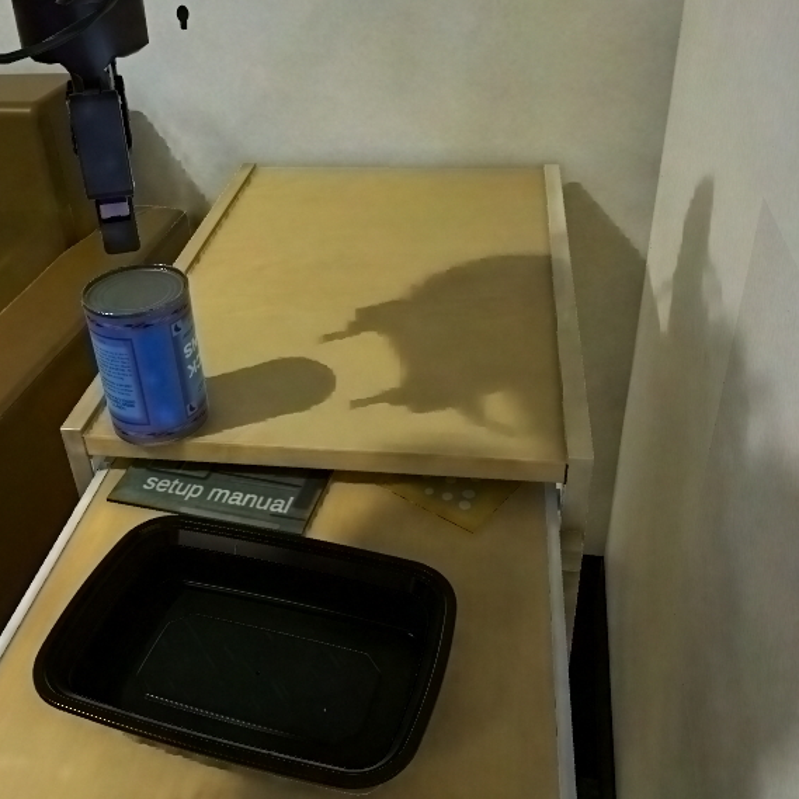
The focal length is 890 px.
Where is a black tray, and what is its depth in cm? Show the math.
Position in the image: (275, 683)
Edge pixels: (70, 599), (440, 692)
Span in pixels = √((440 − 70)² + (692 − 599)²) = 382 px
Actual span ≈ 22.4 cm
Depth = focal length × actual span ÷ span in pixels = 890 × 22.4 ÷ 382 = 52.2 cm
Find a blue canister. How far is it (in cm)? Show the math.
Position in the image: (160, 391)
Edge pixels: (128, 265), (172, 442)
Span in pixels = √((172 − 128)² + (442 − 265)²) = 182 px
Actual span ≈ 13.4 cm
Depth = focal length × actual span ÷ span in pixels = 890 × 13.4 ÷ 182 = 65.5 cm
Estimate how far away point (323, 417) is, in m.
0.676
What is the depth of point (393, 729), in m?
0.492
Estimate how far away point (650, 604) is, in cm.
91.0
